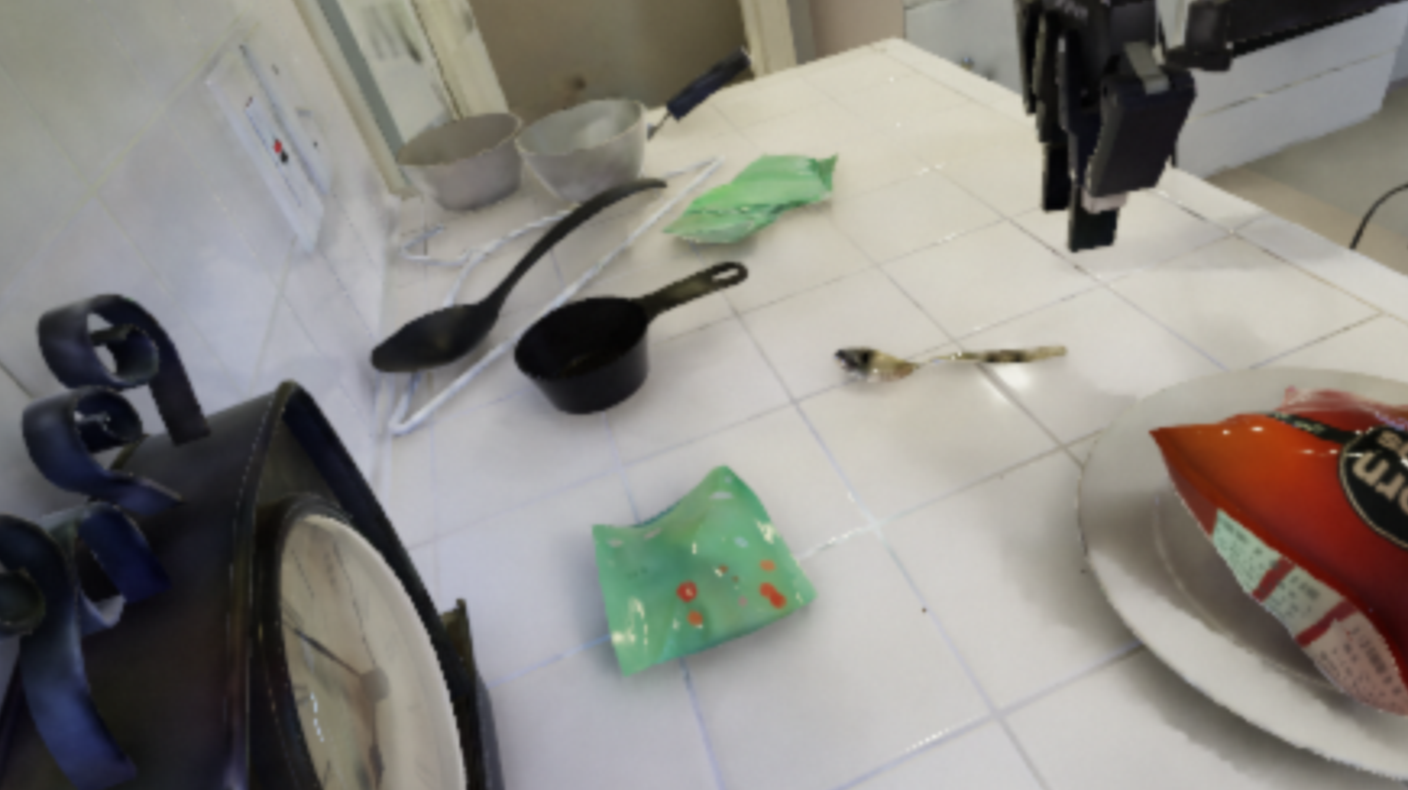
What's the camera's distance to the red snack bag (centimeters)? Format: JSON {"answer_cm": 29.1}
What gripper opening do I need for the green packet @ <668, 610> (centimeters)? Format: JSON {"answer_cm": 8.9}
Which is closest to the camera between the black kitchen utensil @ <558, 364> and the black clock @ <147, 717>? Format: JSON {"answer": "black clock"}
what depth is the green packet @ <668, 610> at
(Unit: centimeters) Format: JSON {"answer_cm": 37.2}
